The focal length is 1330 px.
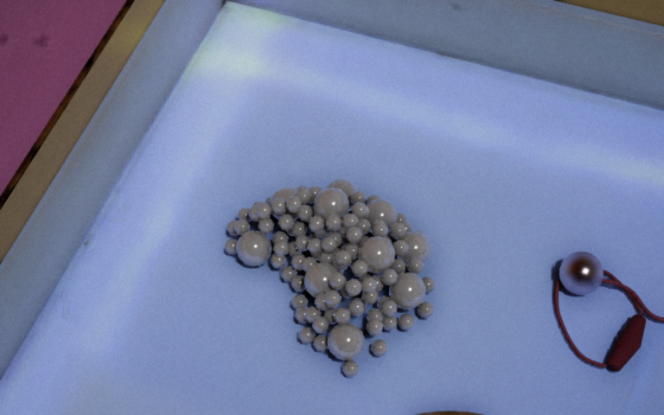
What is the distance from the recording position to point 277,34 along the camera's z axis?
1.169ft

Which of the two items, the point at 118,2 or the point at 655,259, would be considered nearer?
the point at 655,259

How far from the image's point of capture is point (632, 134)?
33.2 centimetres

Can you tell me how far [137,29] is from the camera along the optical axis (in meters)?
0.31

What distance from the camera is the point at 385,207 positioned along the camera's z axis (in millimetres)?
308

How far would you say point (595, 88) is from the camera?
339 millimetres

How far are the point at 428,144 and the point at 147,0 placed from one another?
7.8 cm

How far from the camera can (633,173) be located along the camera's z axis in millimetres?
325

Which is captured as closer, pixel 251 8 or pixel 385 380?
pixel 385 380

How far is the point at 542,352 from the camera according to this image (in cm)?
29.7

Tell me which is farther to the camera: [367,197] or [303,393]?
[367,197]

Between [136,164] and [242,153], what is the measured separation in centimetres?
2.7

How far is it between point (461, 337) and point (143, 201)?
0.09m

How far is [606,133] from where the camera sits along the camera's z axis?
333 mm

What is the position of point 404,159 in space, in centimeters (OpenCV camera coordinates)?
(1.8, -1.2, 33.0)

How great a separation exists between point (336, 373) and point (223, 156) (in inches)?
2.68

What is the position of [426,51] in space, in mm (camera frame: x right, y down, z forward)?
(25, -41, 351)
